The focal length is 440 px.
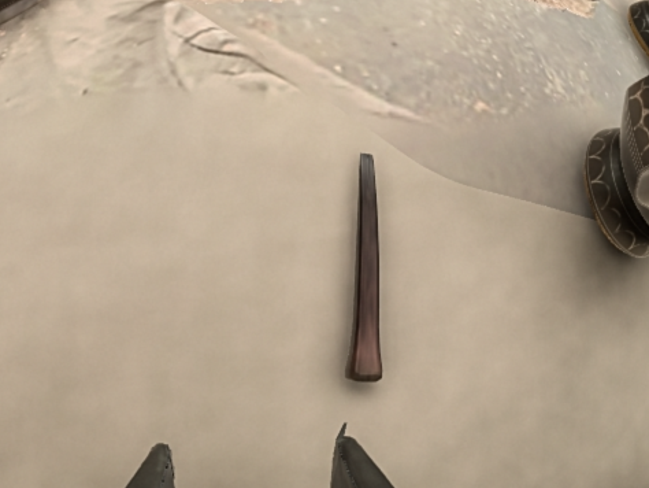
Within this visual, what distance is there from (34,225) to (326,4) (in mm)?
171

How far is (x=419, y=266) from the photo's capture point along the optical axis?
174mm

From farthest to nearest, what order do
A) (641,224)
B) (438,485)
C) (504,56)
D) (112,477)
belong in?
(504,56), (641,224), (438,485), (112,477)

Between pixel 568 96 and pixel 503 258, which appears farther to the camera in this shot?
pixel 568 96

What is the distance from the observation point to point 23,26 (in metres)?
0.160

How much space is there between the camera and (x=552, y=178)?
0.203 metres

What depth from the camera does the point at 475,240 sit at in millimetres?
183

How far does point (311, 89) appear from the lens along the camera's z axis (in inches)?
7.21

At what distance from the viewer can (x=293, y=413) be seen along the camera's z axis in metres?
0.151

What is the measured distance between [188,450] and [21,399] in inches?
2.64

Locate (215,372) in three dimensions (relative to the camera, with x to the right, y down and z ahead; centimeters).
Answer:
(-3.8, 4.6, 14.8)

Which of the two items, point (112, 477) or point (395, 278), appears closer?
point (112, 477)

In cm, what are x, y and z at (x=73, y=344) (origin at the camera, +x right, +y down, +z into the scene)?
(-9.1, 3.8, 13.8)

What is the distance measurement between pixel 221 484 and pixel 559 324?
16.2 centimetres

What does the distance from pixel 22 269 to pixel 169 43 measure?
4.58 inches

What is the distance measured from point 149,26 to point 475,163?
0.538 feet

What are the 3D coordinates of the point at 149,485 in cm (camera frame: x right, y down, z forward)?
(-3.2, 4.7, 7.0)

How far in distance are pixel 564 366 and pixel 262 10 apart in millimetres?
222

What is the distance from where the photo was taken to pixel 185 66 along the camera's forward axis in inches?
6.77

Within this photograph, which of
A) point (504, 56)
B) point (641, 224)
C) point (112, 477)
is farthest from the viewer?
point (504, 56)

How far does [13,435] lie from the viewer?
12.3 centimetres

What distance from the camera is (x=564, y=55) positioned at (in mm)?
232

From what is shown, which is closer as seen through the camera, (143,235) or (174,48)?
(143,235)
